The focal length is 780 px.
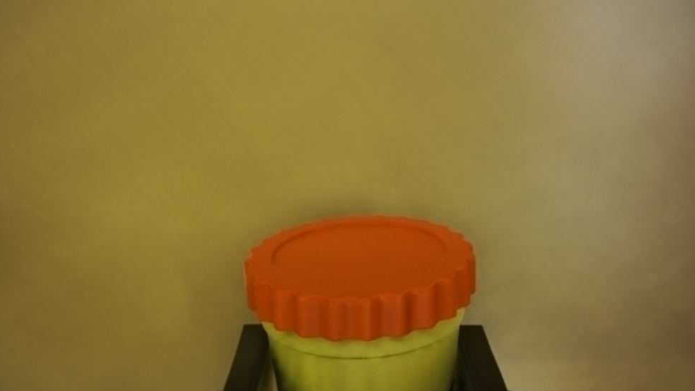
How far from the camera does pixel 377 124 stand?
0.213 m

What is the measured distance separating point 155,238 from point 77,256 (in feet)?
0.074

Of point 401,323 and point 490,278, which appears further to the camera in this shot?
point 490,278

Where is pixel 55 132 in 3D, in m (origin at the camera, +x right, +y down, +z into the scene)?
(-0.080, -0.017, 0.212)

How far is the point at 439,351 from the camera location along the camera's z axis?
15.6cm

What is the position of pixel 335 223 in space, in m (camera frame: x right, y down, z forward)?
(-0.003, 0.007, 0.183)

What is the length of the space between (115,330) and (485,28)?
0.133m

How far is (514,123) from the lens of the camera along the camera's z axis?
21.4 centimetres

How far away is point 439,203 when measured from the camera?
0.217m

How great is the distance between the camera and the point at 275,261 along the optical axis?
165mm

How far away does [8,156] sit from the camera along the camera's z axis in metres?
0.213

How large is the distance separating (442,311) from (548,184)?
0.081 meters

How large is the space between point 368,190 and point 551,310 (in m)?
0.063

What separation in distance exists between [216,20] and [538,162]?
3.79 inches

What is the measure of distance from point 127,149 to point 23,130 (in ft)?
0.093

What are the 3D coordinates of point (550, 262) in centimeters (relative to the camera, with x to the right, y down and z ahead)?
(5.7, 1.9, 22.0)

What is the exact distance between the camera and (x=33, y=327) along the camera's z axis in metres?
0.220

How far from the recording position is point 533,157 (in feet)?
0.707

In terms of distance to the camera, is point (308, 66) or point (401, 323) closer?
point (401, 323)

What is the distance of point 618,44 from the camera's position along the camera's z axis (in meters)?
0.211
